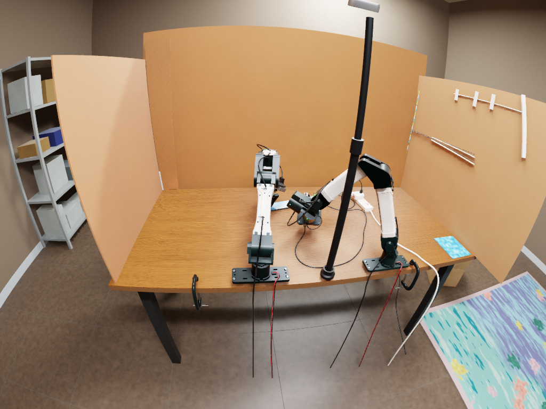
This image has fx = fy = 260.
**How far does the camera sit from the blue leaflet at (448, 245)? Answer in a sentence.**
The blue leaflet at (448, 245) appears at a camera distance of 42.8 inches.

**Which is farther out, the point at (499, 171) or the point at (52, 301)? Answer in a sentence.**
Between the point at (499, 171) and the point at (52, 301), the object deeper in the scene is the point at (52, 301).

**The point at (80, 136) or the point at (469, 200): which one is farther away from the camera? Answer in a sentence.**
Of the point at (80, 136) and the point at (469, 200), the camera is farther from the point at (469, 200).

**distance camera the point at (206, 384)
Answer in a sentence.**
Seen from the camera, the point at (206, 384) lies at a depth of 44.2 inches.

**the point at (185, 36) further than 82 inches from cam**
no

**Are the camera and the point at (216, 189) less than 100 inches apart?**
yes

